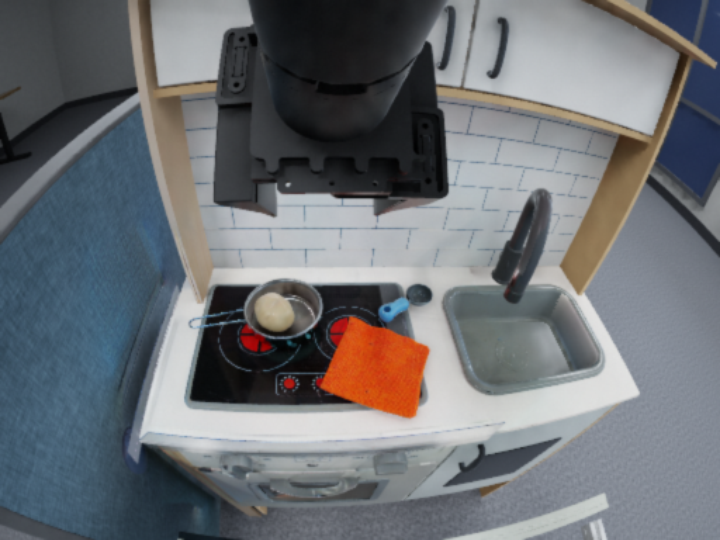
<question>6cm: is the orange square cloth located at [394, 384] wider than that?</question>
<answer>yes</answer>
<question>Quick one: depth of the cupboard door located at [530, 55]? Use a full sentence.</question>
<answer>In this image, the depth of the cupboard door located at [530, 55] is roughly 28.0cm.</answer>
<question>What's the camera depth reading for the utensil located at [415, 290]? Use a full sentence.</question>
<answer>The camera is separated from the utensil located at [415, 290] by 50.1cm.</answer>
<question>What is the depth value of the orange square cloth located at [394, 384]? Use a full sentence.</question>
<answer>The image puts the orange square cloth located at [394, 384] at a depth of 38.7cm.</answer>
